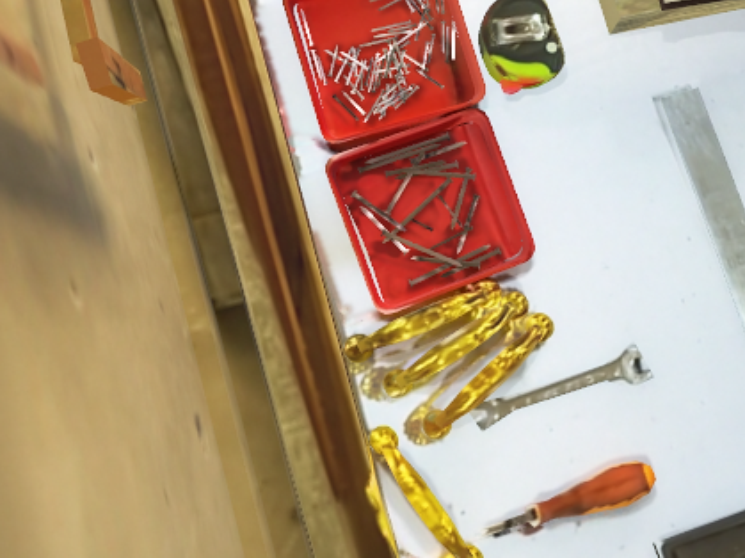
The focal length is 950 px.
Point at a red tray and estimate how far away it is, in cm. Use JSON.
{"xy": [344, 15], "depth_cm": 67.7}
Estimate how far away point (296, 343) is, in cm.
63.2
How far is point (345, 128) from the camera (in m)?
0.664
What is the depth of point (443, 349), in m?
0.618
